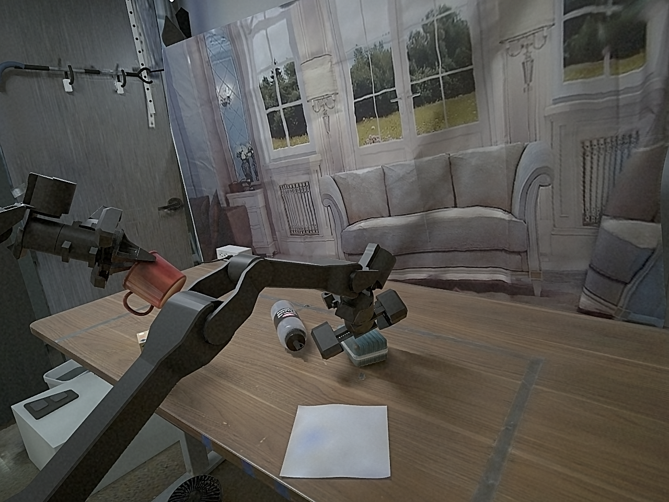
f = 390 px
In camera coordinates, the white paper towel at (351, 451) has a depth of 58.4 centimetres.
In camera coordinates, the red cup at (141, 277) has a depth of 73.3 centimetres.
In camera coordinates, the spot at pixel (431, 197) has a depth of 109.3 centimetres.
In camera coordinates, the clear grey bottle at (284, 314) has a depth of 92.4 centimetres.
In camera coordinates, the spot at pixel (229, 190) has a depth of 158.1 centimetres.
